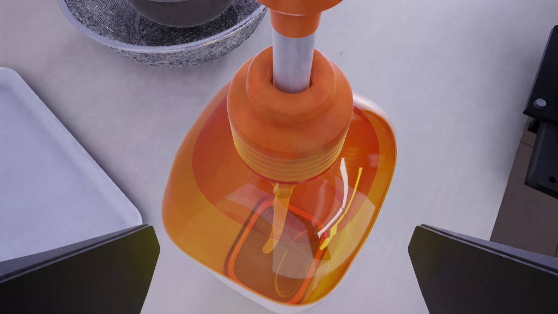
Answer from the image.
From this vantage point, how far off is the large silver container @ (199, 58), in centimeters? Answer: I'd estimate 33.4 cm.
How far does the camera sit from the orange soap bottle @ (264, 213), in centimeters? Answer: That's 11.4 cm.
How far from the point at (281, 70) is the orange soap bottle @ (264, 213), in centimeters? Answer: About 4.9 cm, straight-line.
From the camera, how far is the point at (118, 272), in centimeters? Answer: 8.2 cm or so.
